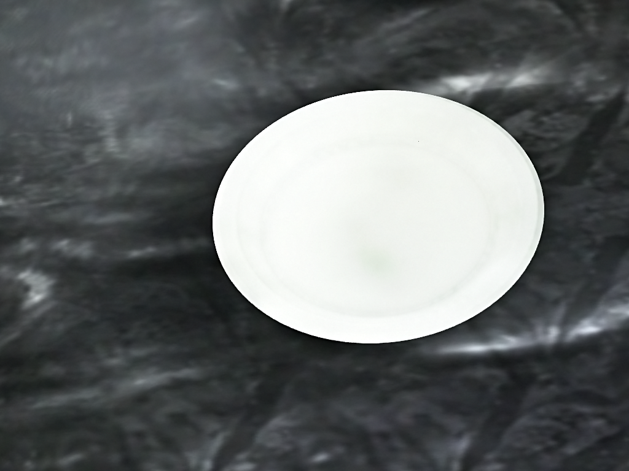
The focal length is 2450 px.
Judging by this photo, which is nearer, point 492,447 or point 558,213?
point 492,447

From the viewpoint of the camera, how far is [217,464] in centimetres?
159.3

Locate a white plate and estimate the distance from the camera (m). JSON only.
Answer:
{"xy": [363, 226], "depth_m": 1.711}

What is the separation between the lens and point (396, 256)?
1.691 meters

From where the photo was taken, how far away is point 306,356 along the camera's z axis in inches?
64.71

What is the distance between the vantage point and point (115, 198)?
5.738ft

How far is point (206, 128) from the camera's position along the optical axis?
5.859 ft

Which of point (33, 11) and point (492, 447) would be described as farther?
point (33, 11)

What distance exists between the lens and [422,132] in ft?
5.762

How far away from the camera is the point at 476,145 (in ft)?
5.698

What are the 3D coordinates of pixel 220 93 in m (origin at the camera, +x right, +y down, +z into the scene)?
(-0.069, -0.105, 1.807)

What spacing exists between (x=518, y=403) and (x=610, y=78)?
0.984 feet

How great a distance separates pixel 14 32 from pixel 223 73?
0.561ft

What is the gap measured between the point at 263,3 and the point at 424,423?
1.362ft

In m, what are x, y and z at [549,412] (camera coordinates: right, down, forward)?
(0.153, 0.116, 1.598)

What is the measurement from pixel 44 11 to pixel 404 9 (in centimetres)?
27.7

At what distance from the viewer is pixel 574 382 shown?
5.287ft
